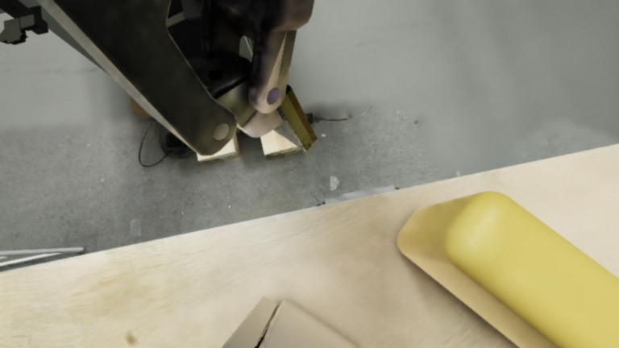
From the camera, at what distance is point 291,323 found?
0.282 m

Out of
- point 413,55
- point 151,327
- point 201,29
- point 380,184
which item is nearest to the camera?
point 151,327

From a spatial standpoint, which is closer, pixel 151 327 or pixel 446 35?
pixel 151 327

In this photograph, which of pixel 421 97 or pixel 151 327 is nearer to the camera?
pixel 151 327

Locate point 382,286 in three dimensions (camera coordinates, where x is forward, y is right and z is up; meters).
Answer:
(0.356, 0.078, -0.121)

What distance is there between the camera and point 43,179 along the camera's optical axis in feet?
4.241

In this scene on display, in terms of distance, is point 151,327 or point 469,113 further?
point 469,113

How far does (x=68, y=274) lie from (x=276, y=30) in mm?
408

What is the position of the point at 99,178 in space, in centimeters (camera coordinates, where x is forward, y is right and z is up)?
(128.9, -81.8, -1.7)

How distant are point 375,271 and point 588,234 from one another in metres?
0.237

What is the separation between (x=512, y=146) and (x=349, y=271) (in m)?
1.205

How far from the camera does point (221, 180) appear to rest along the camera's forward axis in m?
1.280

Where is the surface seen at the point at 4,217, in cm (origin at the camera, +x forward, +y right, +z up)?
(126.9, -116.9, -16.5)

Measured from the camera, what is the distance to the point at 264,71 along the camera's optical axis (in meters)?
0.088

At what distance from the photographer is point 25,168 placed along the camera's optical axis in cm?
130.1

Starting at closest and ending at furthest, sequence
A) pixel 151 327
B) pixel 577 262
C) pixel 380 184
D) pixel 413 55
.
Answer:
pixel 577 262 → pixel 151 327 → pixel 380 184 → pixel 413 55

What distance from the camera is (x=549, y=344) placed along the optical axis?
0.714 ft

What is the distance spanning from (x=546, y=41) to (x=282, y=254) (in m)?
1.550

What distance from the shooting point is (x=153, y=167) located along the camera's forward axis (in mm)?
1294

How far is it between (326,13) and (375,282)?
51.68 inches

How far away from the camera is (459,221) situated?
8.60 inches

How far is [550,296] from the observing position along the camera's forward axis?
0.199m

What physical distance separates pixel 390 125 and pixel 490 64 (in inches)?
19.26
